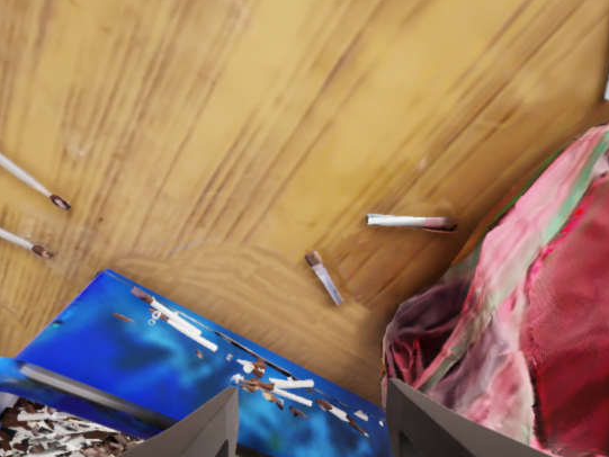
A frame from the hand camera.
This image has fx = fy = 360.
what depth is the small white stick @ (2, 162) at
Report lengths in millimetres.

Approximately 141 mm.

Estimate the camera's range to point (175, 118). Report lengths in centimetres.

Roughly 13.5 cm.

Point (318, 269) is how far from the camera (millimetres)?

Around 171 mm.

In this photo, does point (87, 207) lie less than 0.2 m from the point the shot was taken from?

yes

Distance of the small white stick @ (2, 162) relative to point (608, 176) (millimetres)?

They're about 216 mm apart.

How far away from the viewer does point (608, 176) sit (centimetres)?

Approximately 11.0 cm.

